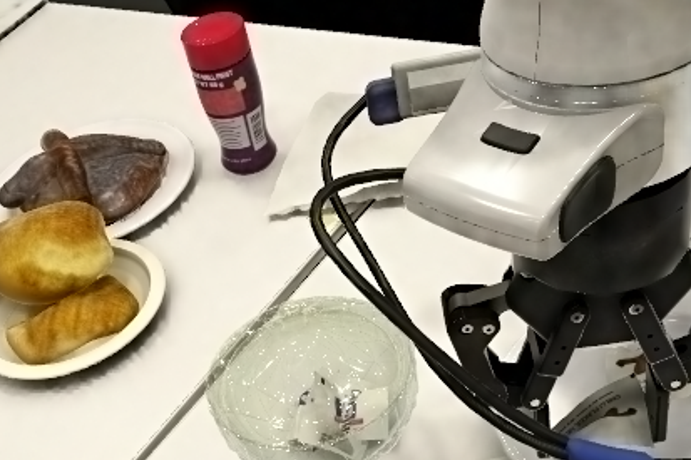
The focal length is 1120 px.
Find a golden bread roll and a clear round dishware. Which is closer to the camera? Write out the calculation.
Golden bread roll: at (76, 248), depth ≈ 78.3 cm
Clear round dishware: at (285, 398), depth ≈ 61.7 cm
Comparison: 61.7 < 78.3
Closer to the camera: clear round dishware
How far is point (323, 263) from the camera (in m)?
0.811
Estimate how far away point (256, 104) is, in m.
0.876
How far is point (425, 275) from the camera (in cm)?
77.5
